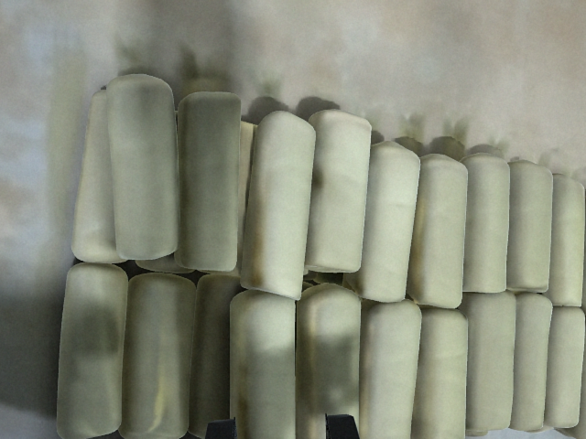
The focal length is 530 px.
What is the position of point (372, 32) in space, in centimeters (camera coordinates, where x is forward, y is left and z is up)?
(27.9, -4.1, 9.8)

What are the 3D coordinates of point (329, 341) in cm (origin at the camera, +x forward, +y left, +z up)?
(20.4, -1.4, -4.7)

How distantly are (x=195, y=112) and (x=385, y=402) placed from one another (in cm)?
13.5

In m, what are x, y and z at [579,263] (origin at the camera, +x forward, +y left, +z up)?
(0.271, -0.143, -0.022)

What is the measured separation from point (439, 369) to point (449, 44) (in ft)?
0.587

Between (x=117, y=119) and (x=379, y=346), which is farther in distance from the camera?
(x=379, y=346)

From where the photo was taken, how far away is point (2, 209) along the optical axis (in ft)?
0.658

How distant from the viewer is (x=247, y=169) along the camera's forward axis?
0.220 m

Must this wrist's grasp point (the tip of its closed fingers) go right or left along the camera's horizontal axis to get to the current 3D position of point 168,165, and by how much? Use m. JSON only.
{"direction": "left", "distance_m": 0.040}

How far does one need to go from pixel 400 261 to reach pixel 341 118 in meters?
0.064

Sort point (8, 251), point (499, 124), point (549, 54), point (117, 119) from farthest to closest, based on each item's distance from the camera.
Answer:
point (549, 54), point (499, 124), point (8, 251), point (117, 119)

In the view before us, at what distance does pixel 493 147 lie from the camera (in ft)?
1.013

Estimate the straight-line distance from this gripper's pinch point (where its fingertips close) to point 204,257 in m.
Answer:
0.063

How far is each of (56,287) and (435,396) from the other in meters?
0.162

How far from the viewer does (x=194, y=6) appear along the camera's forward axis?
0.239m

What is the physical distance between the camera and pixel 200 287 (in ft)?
0.715

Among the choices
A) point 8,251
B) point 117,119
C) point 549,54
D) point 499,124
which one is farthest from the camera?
point 549,54

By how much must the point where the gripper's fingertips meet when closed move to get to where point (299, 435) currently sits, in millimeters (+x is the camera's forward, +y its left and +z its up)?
(42, -6, -18)

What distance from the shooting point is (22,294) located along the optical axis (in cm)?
20.1

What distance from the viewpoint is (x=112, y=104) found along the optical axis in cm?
17.8

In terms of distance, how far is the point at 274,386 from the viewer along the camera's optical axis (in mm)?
196

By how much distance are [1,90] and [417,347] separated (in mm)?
196

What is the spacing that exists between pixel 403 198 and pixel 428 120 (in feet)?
0.282

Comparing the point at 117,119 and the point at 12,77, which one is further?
the point at 12,77

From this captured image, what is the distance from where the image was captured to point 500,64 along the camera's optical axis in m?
0.315

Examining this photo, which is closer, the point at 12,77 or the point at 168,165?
the point at 168,165
